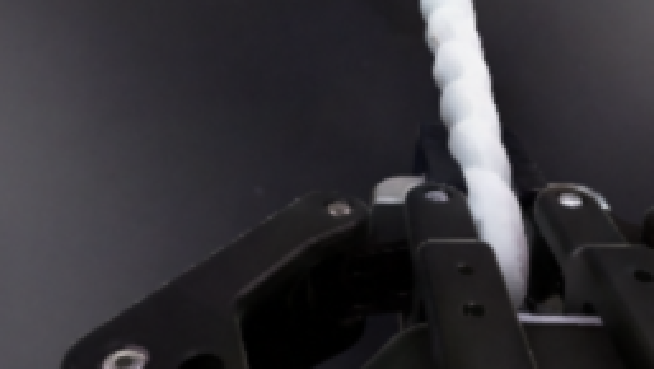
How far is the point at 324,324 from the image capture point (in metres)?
0.13

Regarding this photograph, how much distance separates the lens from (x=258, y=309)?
103mm

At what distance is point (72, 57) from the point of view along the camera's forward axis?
0.718 feet

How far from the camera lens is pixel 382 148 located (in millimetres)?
196

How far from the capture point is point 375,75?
214mm

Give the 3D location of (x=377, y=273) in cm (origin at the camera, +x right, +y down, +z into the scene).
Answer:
(0.9, 1.5, 12.3)

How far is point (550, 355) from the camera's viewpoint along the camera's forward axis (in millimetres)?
93

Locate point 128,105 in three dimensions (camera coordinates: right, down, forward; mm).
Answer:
(-60, -25, 206)

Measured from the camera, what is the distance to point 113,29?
22.7cm

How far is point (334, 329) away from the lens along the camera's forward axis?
0.13 meters

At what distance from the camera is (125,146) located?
19.7cm

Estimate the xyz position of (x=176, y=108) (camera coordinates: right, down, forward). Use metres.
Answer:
(-0.046, -0.024, 0.206)
